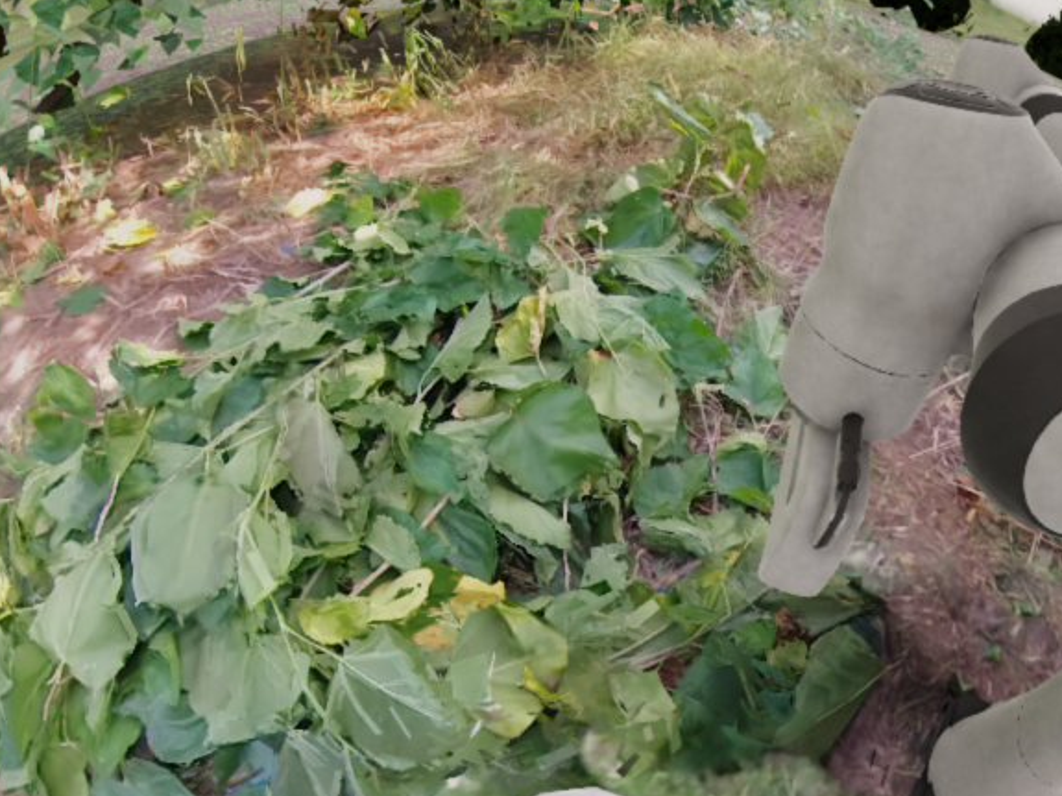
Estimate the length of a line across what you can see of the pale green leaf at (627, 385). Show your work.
True span ≈ 12.3 cm
Edge pixels: (591, 372), (679, 404)
Span in the image = sqrt((679 - 591)^2 + (404 - 372)^2) = 94 px
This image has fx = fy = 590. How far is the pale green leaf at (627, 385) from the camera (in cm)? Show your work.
Depth = focal length * true span / span in the image = 590 * 12.3 / 94 = 77.2 cm
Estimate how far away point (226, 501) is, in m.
0.506
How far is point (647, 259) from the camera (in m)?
1.059
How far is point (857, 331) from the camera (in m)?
0.254
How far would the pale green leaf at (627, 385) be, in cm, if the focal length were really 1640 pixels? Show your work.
Depth = focal length * true span / span in the image = 1640 * 12.3 / 94 = 214.6 cm
